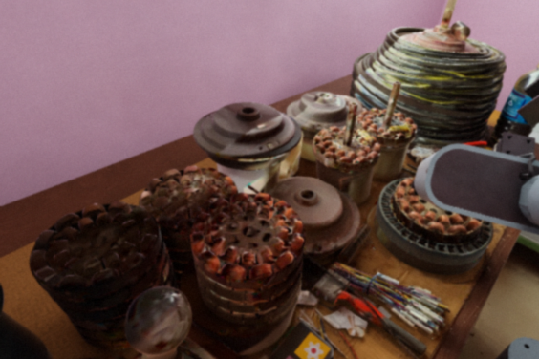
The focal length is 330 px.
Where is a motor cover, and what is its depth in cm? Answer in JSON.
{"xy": [253, 137], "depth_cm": 48.2}
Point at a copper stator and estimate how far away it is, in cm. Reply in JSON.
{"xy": [336, 155], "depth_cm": 55.9}
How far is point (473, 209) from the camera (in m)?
0.234
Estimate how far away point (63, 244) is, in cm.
32.7
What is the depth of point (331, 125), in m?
0.645
